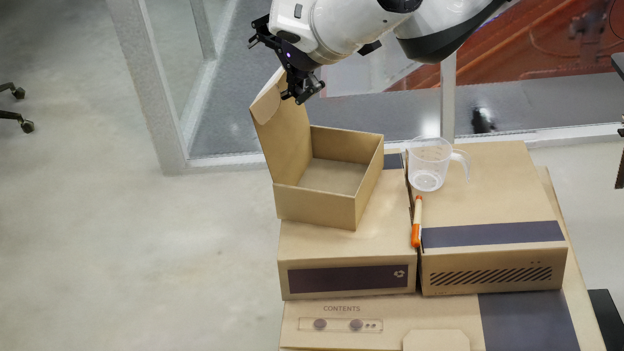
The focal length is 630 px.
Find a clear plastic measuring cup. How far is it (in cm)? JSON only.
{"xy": [428, 159], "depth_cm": 122.9}
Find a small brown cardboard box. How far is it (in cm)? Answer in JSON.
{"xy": [342, 169], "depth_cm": 127.8}
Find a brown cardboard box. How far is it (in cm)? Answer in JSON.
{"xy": [302, 257], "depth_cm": 109.1}
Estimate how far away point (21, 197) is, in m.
2.619
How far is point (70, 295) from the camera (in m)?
2.114
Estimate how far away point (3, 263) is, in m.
2.289
